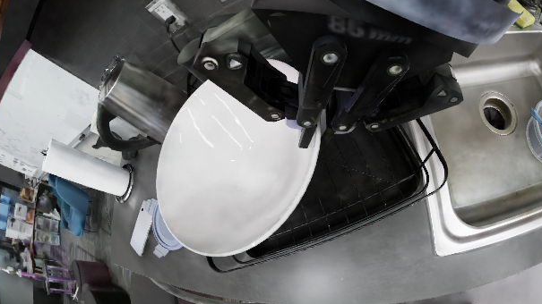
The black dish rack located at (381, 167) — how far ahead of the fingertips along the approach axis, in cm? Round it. 14 cm
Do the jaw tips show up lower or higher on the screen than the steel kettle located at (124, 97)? lower
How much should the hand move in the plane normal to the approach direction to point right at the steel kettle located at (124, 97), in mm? left by 338 mm, up by 183 mm
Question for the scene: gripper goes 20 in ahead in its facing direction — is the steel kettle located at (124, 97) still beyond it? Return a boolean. false
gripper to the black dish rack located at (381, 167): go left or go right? right
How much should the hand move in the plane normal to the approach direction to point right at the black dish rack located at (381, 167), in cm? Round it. right by 14 cm, up by 2 cm
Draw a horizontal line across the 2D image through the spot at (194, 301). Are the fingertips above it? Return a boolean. true
